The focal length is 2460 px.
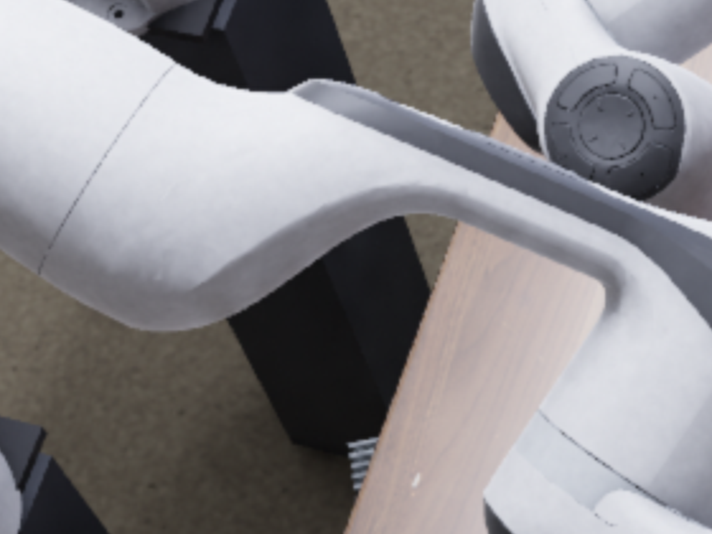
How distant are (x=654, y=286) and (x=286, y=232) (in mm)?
154

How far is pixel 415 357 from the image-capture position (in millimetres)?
1697

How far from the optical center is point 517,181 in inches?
40.53

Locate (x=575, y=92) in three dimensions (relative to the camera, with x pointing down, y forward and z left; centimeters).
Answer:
(-8.4, 119.3, -10.5)

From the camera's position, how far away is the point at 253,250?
3.347 ft

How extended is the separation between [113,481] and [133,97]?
1.689 meters

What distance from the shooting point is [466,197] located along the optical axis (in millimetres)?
1030

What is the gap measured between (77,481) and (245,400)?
0.204 metres

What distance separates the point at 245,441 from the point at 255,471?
39mm

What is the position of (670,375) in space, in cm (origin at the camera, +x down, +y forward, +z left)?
(4.4, 102.0, -12.8)

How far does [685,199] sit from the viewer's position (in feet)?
3.936

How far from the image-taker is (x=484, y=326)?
169.8cm

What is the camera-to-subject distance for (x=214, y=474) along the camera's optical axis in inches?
104.44

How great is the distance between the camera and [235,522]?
2.622 metres

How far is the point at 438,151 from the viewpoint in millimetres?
1029

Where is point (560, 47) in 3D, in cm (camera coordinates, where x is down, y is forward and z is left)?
(-10.8, 121.8, -10.0)
